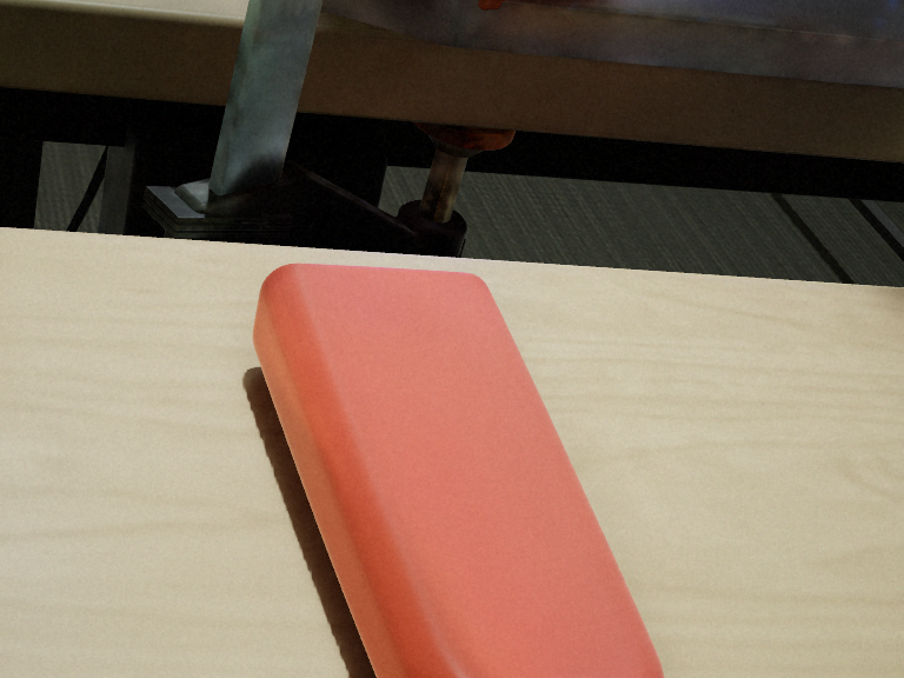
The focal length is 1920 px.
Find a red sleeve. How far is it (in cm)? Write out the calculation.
Pixel: (371, 413)
Endpoints: (320, 531), (560, 437)
Size in pixels = sqrt((560 - 320)^2 + (531 - 437)^2) = 258 px
Physical size ≈ 4.1 cm
Depth = focal length * physical size / size in pixels = 1920 * 4.1 / 258 = 30.5 cm
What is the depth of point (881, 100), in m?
0.543
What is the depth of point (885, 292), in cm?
42.0
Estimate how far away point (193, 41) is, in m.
0.478
